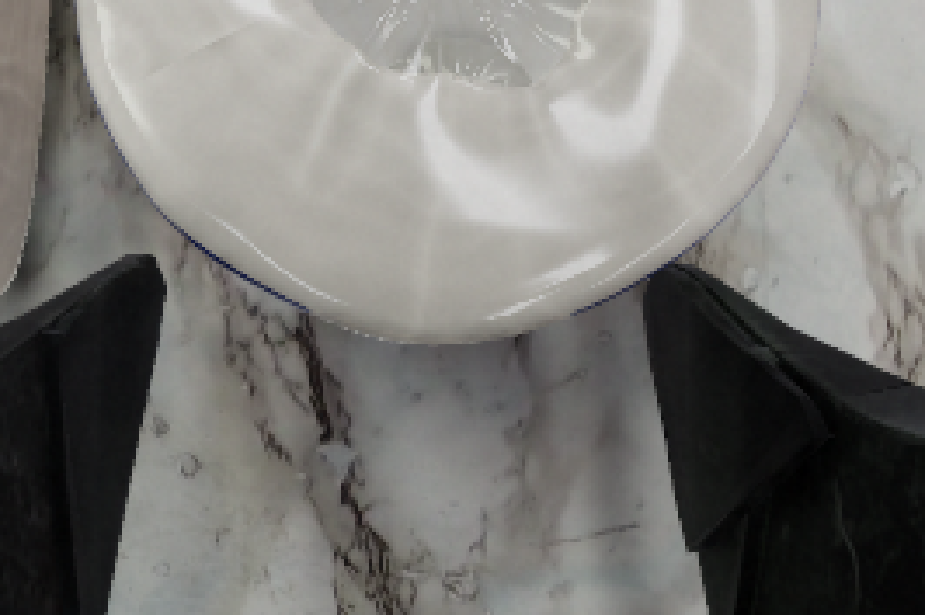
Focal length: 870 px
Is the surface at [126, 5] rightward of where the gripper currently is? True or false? false
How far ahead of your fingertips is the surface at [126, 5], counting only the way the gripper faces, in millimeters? The approach depth from the fingertips to the surface at [126, 5] is about 7 mm.
